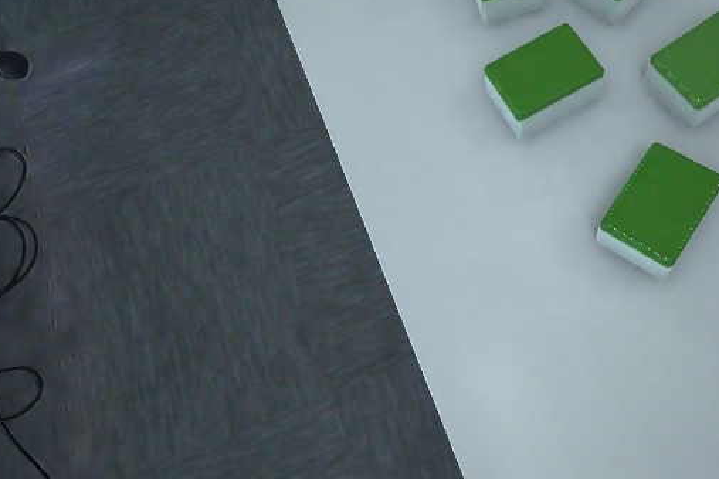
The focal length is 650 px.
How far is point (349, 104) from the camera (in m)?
0.380
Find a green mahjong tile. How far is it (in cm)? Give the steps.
Pixel: (664, 216)
Edges: (627, 259), (689, 158)
Apparent span = √((689 - 627)² + (259 - 158)²) = 119 px
Actual span ≈ 5.6 cm
Depth = focal length · actual span / apparent span = 650 · 5.6 / 119 = 30.6 cm
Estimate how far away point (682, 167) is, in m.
0.307
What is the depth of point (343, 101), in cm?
38.1
